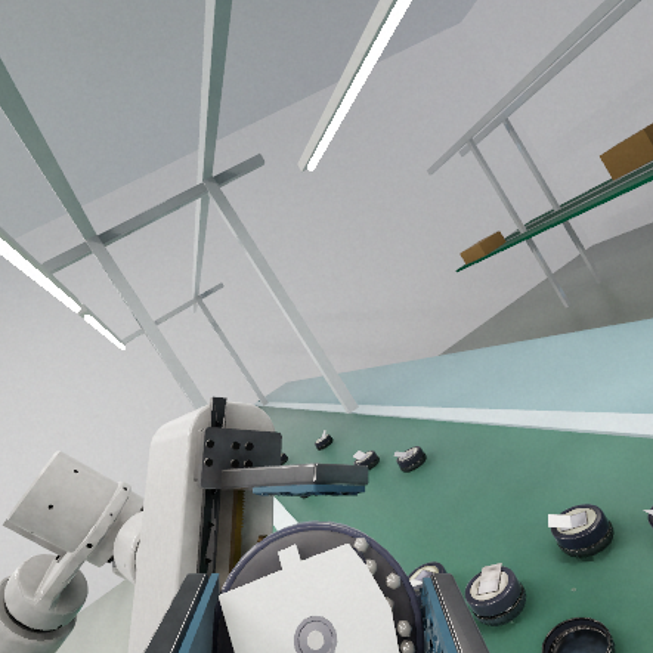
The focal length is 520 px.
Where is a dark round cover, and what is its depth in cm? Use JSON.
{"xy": [585, 652], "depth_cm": 40.5}
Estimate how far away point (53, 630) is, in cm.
41.1
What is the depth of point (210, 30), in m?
1.001
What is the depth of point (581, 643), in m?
0.414
